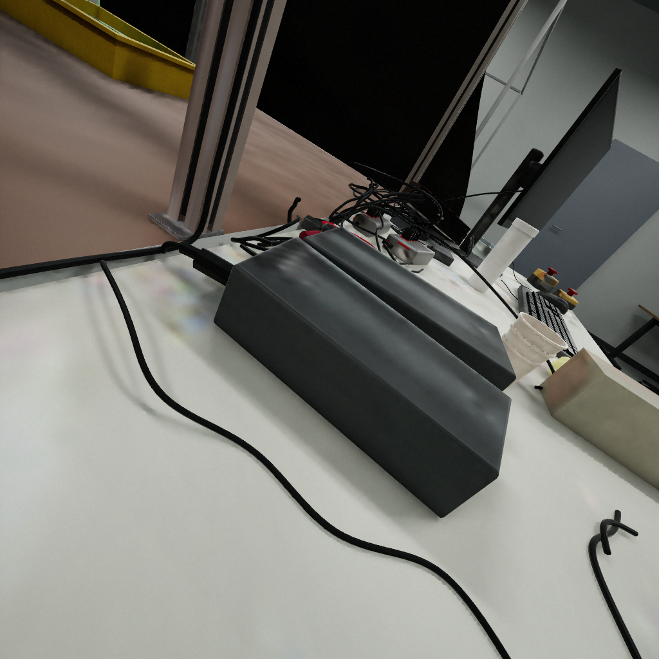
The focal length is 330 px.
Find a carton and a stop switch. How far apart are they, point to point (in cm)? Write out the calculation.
Carton: pixel (625, 423), depth ≈ 40.0 cm
Stop switch: pixel (538, 275), depth ≈ 125.6 cm
Gap across the image ≈ 53.5 cm
Depth gap = 125.6 - 40.0 = 85.6 cm
Straight-line distance = √(gap across the image² + depth gap²) = √(53.5² + 85.6²) = 100.9 cm
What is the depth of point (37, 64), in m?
0.54
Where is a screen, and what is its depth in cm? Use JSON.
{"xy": [594, 125], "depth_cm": 74.7}
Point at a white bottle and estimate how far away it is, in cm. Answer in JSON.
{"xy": [522, 231], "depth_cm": 70.0}
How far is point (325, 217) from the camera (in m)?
0.63
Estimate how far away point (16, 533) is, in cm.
12.6
